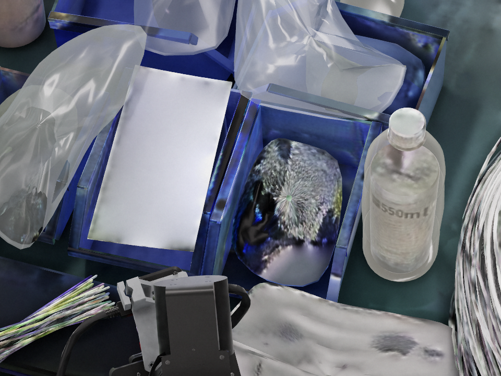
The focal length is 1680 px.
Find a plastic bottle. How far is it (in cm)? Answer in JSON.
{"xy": [405, 201], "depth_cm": 143.1}
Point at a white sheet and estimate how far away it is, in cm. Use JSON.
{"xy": [152, 125], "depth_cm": 154.8}
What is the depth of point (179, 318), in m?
1.233
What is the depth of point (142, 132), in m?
1.547
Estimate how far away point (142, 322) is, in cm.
134.4
